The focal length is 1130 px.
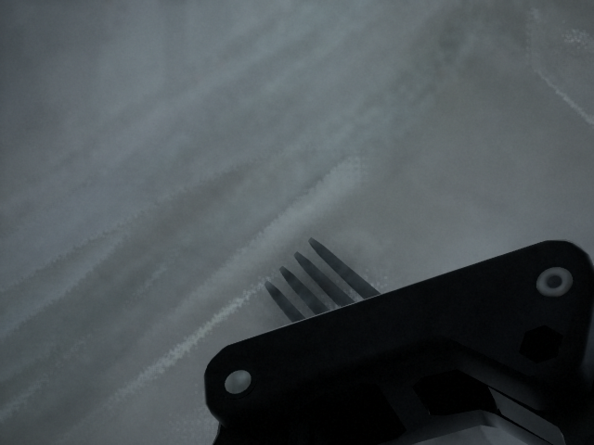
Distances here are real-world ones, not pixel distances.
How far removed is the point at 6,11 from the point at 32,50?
0.50 inches

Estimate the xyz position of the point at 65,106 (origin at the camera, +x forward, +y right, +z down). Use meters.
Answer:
(0.267, -0.055, -0.028)

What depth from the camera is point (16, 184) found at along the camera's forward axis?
0.27 metres

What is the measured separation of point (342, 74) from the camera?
0.33 m

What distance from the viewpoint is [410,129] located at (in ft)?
1.11

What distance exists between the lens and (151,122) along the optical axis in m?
0.29

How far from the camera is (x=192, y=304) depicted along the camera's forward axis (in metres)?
0.29

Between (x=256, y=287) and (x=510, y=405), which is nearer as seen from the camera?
(x=510, y=405)

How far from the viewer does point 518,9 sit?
0.36m

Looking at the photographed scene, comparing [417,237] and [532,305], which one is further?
[417,237]

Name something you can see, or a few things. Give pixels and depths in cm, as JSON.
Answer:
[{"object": "small fork", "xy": [356, 283], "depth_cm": 28.7}]

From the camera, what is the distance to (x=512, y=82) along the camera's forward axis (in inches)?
13.86

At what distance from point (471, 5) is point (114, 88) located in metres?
0.14

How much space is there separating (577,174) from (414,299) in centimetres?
18.0

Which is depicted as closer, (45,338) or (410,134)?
(45,338)

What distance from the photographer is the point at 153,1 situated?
0.27 metres

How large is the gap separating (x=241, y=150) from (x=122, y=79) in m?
0.05

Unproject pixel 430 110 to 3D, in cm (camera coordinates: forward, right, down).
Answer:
(34.3, 4.1, -3.4)
